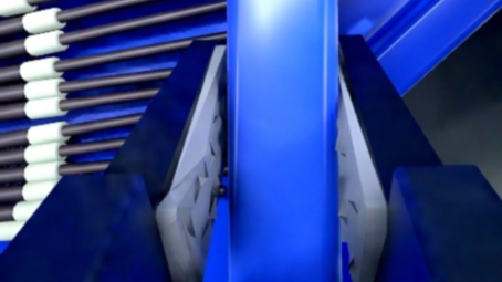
Q: find the forward offset of the pin seen at (11, 75) from the fingertips along the approach axis
Give it in centimeters.
A: Approx. 2.3cm.
Q: How far must the arm move sideways so the gripper is aligned with the pin seen at (11, 75) (centimeters)?
A: Maybe 6.9cm to the left.
